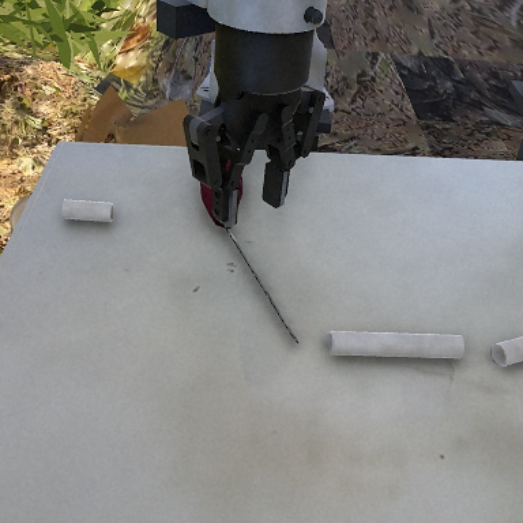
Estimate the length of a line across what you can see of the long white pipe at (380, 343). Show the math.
True span ≈ 11.2 cm
Edges: (325, 342), (464, 346)
Span in pixels = √((464 - 325)² + (346 - 342)²) = 139 px
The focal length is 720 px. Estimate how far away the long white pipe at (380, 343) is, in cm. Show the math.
Depth = focal length · true span / span in pixels = 720 · 11.2 / 139 = 58.0 cm
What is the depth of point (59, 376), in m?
0.55
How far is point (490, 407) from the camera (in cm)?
55.6
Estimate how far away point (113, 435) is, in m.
0.51
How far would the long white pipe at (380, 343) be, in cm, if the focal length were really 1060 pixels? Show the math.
Depth = focal length · true span / span in pixels = 1060 · 11.2 / 139 = 85.4 cm
